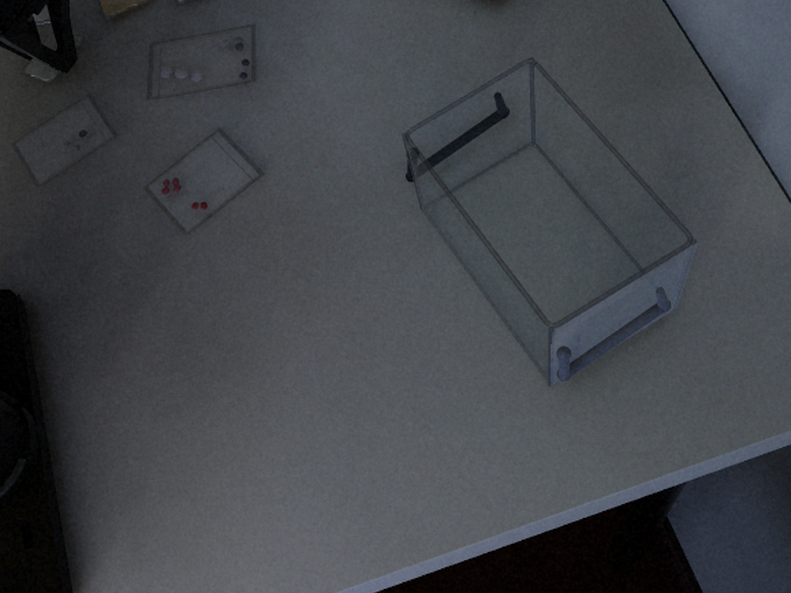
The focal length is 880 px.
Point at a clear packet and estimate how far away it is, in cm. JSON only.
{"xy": [237, 49], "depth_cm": 58.4}
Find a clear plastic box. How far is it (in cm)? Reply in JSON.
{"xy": [577, 280], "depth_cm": 48.2}
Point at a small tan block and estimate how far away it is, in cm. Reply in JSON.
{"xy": [108, 2], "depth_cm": 62.1}
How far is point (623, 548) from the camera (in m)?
0.987
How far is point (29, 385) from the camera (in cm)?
50.2
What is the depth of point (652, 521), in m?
0.824
